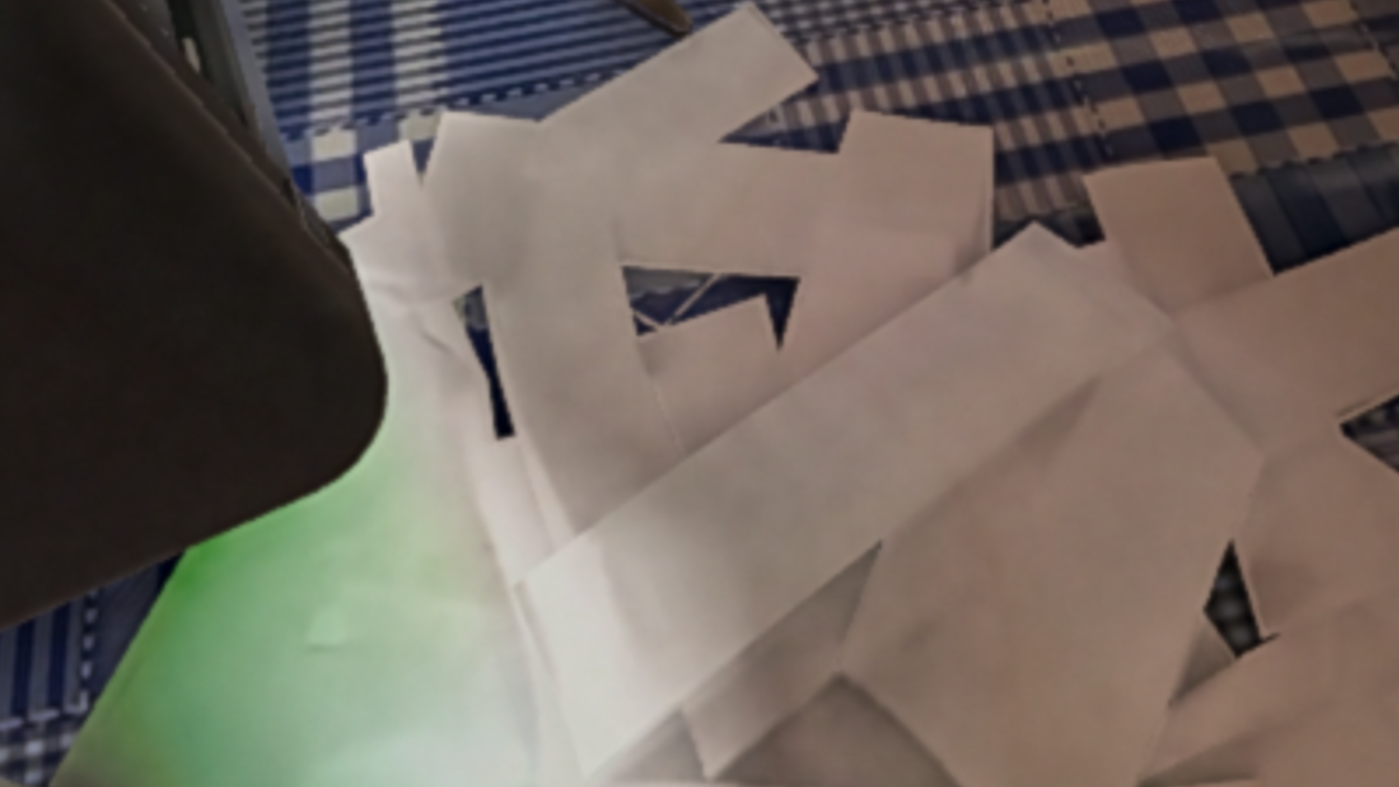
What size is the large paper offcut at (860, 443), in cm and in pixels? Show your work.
True size: about 13.4 cm
Edges: (549, 681), (1097, 263)
Size in pixels = sqrt((1097 - 549)^2 + (681 - 263)^2) = 689 px
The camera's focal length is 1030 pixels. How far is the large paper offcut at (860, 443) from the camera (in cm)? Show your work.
Depth = focal length * true size / size in pixels = 1030 * 13.4 / 689 = 20.0 cm
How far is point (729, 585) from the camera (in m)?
0.180
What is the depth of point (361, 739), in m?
0.181
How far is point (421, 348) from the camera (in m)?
0.220
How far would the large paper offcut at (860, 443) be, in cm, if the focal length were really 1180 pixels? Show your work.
Depth = focal length * true size / size in pixels = 1180 * 13.4 / 689 = 22.9 cm
